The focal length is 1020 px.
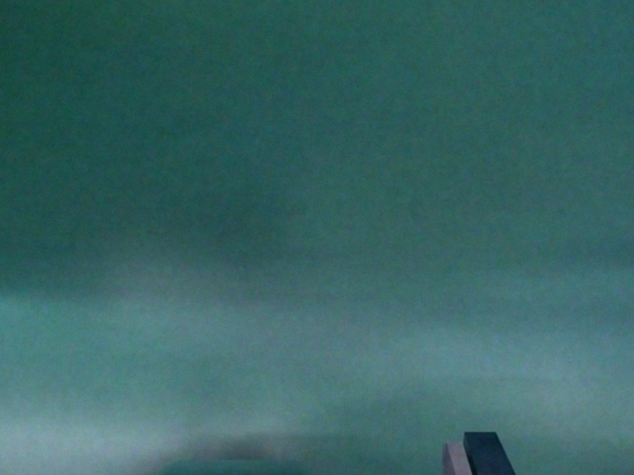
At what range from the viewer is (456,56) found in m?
0.222

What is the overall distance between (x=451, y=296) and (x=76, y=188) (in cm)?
8.3

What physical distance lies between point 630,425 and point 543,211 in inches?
1.91

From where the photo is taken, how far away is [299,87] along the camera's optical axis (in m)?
0.219

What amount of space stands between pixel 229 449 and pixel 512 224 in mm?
77

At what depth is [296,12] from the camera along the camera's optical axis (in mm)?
221

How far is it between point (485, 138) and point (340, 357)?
0.056 meters

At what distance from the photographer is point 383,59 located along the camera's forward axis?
221 millimetres

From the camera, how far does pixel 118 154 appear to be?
8.49 inches

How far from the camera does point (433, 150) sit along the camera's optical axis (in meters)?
0.220

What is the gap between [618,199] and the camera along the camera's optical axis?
0.221 metres

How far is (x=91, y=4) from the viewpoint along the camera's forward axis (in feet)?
0.718

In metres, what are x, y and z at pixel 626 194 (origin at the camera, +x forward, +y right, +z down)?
(0.221, 0.066, -0.009)

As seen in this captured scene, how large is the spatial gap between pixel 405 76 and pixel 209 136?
44mm

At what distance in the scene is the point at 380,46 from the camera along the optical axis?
0.221 metres

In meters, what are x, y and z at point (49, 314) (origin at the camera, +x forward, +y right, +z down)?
(0.211, -0.056, 0.016)

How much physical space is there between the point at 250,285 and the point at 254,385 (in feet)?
0.069

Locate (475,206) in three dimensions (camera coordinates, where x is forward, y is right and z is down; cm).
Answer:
(21.9, 3.4, -0.7)
